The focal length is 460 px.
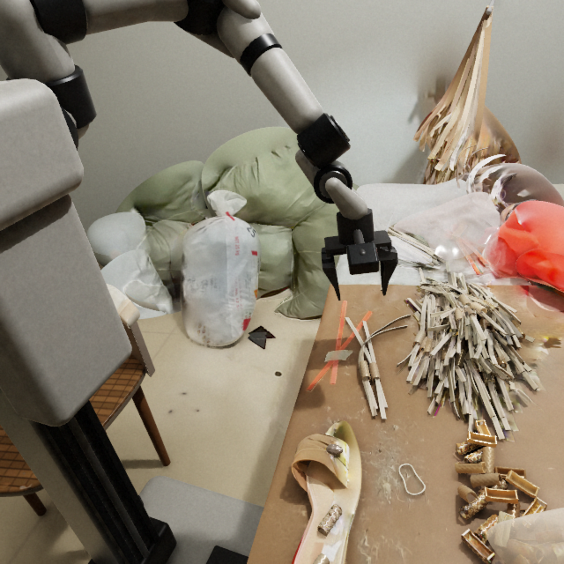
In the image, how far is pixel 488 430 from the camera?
633 millimetres

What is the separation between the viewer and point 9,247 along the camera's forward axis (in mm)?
523

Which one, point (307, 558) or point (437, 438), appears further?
point (437, 438)

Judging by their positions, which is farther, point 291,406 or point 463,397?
point 291,406

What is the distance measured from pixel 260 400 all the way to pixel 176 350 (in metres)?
0.520

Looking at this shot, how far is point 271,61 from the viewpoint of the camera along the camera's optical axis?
0.666 metres

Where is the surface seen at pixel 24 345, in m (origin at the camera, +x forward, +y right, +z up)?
(0.553, -0.307, -0.076)

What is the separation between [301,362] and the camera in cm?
186.7

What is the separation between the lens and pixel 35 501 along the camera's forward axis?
1412 mm

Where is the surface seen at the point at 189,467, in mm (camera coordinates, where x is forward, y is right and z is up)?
(1519, -301, -606)

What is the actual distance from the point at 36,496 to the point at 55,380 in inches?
42.31

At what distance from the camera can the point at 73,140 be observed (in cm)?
57.7

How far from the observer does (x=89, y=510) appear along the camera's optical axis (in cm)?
85.3

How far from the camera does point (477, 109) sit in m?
1.397

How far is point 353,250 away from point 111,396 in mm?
856

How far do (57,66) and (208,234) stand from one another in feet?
4.771

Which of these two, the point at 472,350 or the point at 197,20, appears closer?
the point at 197,20
